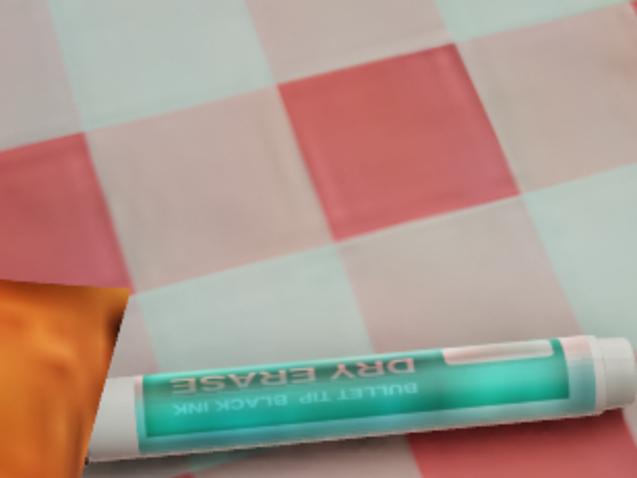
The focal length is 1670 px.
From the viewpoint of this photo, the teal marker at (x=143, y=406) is 29.9 centimetres away.
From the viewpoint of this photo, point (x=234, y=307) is 32.8 centimetres away.
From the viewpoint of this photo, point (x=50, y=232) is 33.7 centimetres away.
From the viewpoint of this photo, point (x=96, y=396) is 20.7 centimetres away.
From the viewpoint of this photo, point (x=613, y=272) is 33.3 centimetres away.
